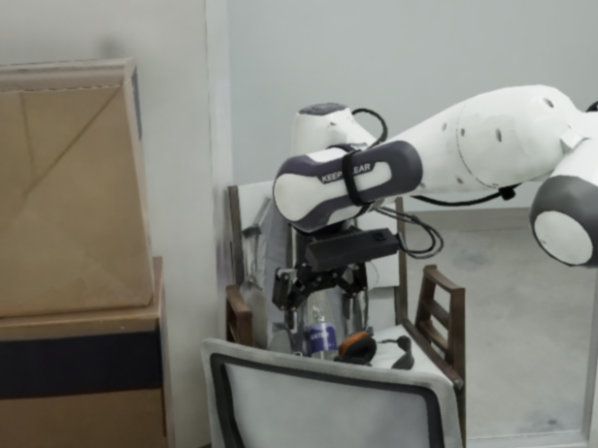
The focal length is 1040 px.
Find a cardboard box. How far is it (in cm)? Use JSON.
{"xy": [38, 146], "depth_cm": 222.3}
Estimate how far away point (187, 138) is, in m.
2.638
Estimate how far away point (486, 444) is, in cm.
317.5
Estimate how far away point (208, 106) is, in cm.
261.4
